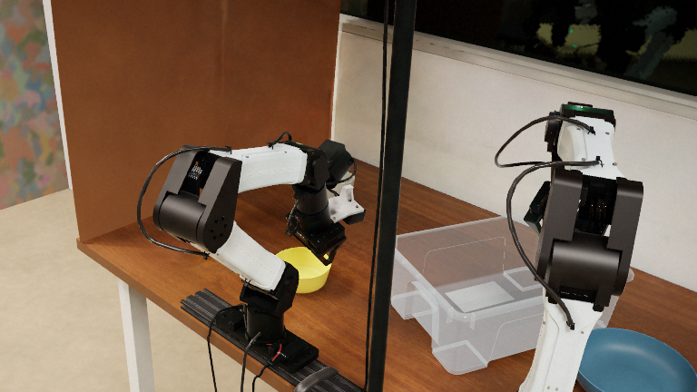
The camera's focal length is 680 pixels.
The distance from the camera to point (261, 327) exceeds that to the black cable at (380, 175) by 0.9 feet.
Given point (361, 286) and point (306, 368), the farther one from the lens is point (361, 286).
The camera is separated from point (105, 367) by 7.3 feet.
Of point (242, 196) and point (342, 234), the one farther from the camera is point (242, 196).
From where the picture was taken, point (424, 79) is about 5.7 feet away.
